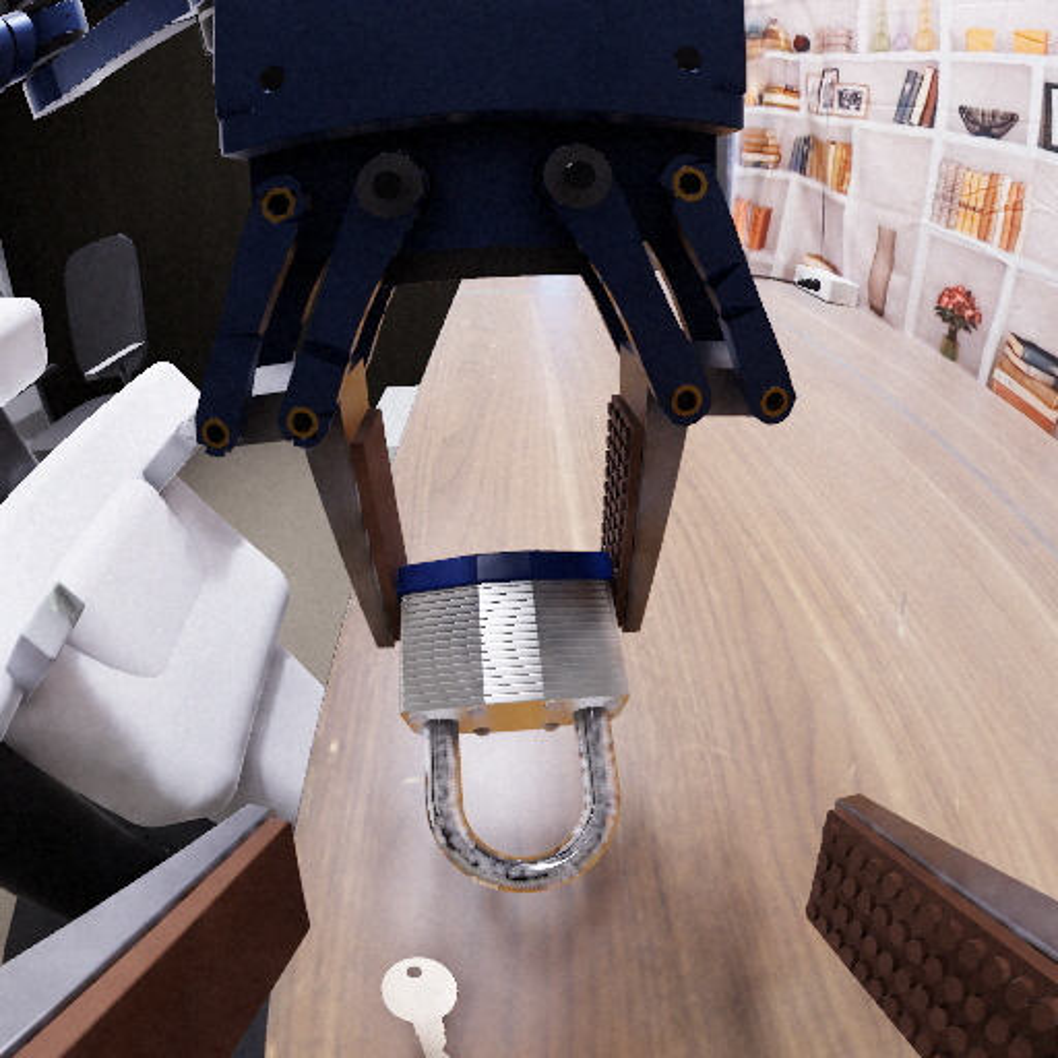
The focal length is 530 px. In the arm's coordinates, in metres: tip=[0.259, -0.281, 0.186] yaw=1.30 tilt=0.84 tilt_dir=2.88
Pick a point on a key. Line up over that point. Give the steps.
Key: at (424, 1011)
Going straight down, the gripper lands at: (547, 931)
Error right in the picture ≈ -0.035 m
Error up in the picture ≈ -0.028 m
Picture right, in the arm's axes = (cos(yaw), sin(yaw)) = (cos(1.30), sin(1.30)) = (0.267, 0.964)
Picture up, in the arm's axes = (-sin(yaw), cos(yaw)) = (-0.964, 0.267)
Move = error right × picture right + error up × picture up = -0.035 × (0.267, 0.964) + (-0.028) × (-0.964, 0.267) = (0.018, -0.041) m
Goal = tip + move = (0.259, -0.281) + (0.018, -0.041) = (0.277, -0.322) m
Length of the move = √(0.018² + (-0.041)²) = 0.045 m
Already lined up (within 0.02 m)? 0.045 ≥ 0.02, so no
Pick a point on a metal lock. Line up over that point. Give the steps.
Metal lock: at (532, 610)
Going straight down, the gripper lands at: (547, 931)
Error right in the picture ≈ -0.004 m
Error up in the picture ≈ 0.053 m
Picture right, in the arm's axes = (cos(yaw), sin(yaw)) = (cos(1.30), sin(1.30)) = (0.267, 0.964)
Picture up, in the arm's axes = (-sin(yaw), cos(yaw)) = (-0.964, 0.267)
Move = error right × picture right + error up × picture up = -0.004 × (0.267, 0.964) + 0.053 × (-0.964, 0.267) = (-0.052, 0.010) m
Goal = tip + move = (0.259, -0.281) + (-0.052, 0.010) = (0.207, -0.271) m
Length of the move = √((-0.052)² + 0.010²) = 0.053 m
Already lined up (within 0.02 m)? 0.053 ≥ 0.02, so no
